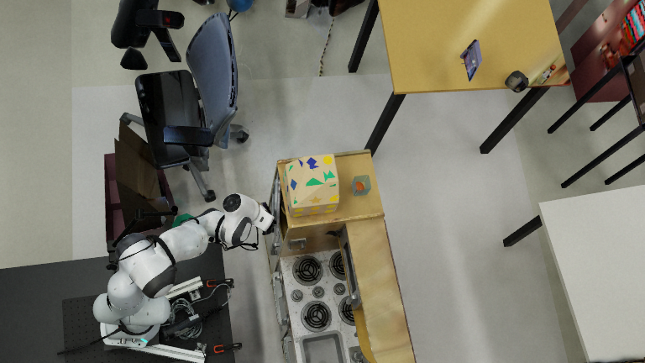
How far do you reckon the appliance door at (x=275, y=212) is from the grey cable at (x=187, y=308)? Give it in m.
0.52
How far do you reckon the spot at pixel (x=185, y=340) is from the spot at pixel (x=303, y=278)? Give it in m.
0.58
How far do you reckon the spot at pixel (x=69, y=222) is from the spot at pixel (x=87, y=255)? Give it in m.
0.20
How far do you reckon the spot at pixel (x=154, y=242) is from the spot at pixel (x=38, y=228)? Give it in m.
1.65
